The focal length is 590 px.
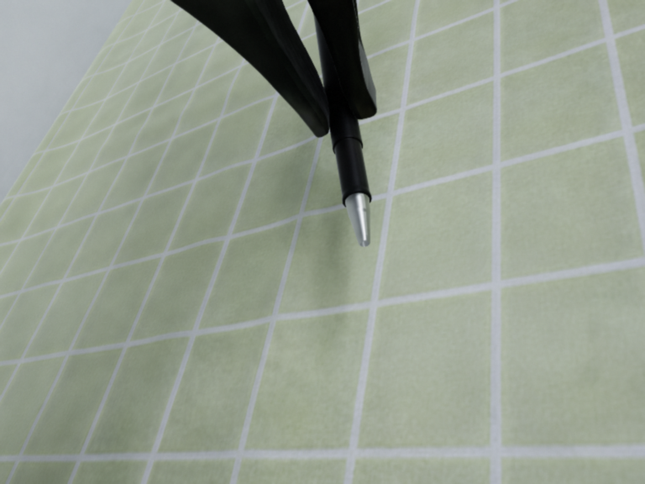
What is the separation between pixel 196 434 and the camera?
0.194 m

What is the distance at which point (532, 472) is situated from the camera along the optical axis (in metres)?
0.131

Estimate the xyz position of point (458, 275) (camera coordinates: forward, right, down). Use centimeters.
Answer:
(17.6, 4.1, 1.0)

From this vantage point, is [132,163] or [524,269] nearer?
[524,269]

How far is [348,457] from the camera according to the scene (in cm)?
15.8

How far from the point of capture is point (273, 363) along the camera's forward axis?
193mm

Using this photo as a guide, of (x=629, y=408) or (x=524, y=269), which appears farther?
(x=524, y=269)

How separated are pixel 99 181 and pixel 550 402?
1.024 ft

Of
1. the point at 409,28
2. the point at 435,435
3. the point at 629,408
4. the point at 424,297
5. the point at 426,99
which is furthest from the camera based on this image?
the point at 409,28

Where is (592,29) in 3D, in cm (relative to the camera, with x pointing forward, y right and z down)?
(20.9, 9.6, -7.6)

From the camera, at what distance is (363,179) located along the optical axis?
168 millimetres

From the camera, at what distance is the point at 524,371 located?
146mm

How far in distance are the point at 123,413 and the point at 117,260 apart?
97 millimetres

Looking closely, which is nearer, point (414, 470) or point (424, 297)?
point (414, 470)

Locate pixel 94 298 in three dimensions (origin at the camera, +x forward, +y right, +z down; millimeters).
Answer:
(284, -110, 27)

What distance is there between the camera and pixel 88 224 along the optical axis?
1.115ft

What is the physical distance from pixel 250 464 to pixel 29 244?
26.2 cm

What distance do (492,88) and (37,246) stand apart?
0.932 feet

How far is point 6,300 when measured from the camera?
0.338 meters

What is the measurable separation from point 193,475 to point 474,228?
11.7 cm

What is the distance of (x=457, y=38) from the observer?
252 millimetres

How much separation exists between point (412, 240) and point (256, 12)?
86 millimetres

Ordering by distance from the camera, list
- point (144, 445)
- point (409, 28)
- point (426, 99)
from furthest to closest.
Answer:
1. point (409, 28)
2. point (426, 99)
3. point (144, 445)
